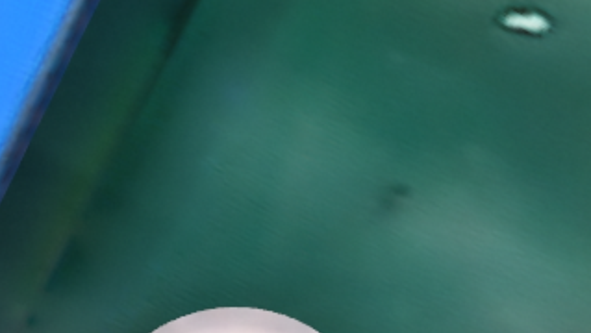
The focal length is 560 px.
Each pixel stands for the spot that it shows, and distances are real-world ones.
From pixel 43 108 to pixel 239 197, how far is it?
0.182ft

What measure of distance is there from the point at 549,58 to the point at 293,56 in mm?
63

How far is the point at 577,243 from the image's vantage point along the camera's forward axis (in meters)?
0.153

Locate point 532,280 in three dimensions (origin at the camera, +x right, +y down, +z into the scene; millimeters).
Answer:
(60, 29, 153)

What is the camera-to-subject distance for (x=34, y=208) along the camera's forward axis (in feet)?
0.444

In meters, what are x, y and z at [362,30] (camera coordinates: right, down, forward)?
(0.016, -0.033, 0.141)

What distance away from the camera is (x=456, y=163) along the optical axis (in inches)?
5.80

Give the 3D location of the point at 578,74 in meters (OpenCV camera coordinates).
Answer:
(0.069, -0.023, 0.149)

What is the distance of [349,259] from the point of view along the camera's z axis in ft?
0.481

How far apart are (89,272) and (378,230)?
7.5 cm

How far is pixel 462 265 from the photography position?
15.0 cm

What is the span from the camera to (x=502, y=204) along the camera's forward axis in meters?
0.150

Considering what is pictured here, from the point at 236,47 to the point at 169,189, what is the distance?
39mm

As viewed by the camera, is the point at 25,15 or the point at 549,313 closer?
the point at 25,15

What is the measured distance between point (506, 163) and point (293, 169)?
0.176 feet

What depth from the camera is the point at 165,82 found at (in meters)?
0.136

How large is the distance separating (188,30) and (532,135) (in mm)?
90

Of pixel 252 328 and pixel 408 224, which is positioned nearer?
pixel 252 328

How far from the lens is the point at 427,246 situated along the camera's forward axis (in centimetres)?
14.9

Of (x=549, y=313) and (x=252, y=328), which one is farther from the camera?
(x=549, y=313)

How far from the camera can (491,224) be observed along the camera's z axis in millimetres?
150
